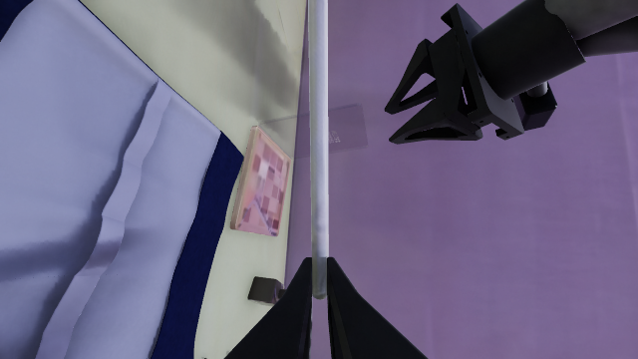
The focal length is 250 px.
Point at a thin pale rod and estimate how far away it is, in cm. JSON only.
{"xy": [318, 18], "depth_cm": 9.1}
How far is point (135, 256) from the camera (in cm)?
14.7
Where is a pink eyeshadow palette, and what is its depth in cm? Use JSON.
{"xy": [294, 130], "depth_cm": 28.8}
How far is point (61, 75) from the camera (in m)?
0.111
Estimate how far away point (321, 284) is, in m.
0.107
